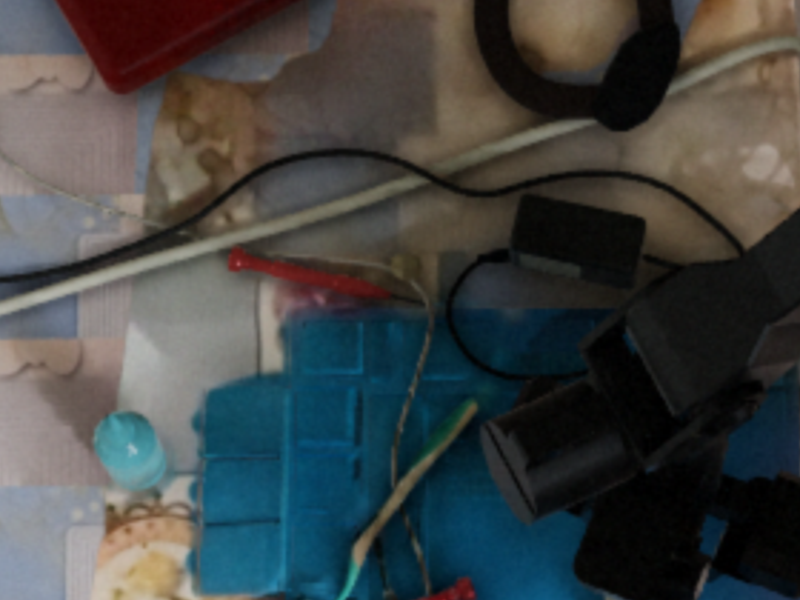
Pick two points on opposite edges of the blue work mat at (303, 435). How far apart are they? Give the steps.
Physical size ≈ 17.1 cm
Edges: (276, 597), (325, 309)
Apparent size = √((325 - 276)² + (597 - 309)²) = 292 px
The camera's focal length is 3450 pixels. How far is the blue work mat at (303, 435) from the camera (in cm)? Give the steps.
Distance from the camera = focal length × physical size / apparent size = 3450 × 17.1 / 292 = 202.0 cm
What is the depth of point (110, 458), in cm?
191.4
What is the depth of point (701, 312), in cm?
168.8
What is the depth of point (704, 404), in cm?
169.5
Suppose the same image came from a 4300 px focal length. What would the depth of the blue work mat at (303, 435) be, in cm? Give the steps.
Distance from the camera = focal length × physical size / apparent size = 4300 × 17.1 / 292 = 251.8 cm
